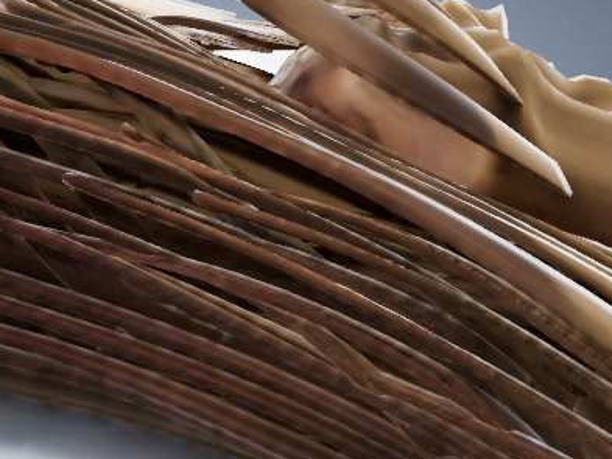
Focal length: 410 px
The difference in camera distance, point <215, 254> minus point <477, 360>, is 3.9cm.
Point <510, 380> appears at a camera distance of 11.0cm.
From the lens, point <394, 147> is about 18.3cm away.
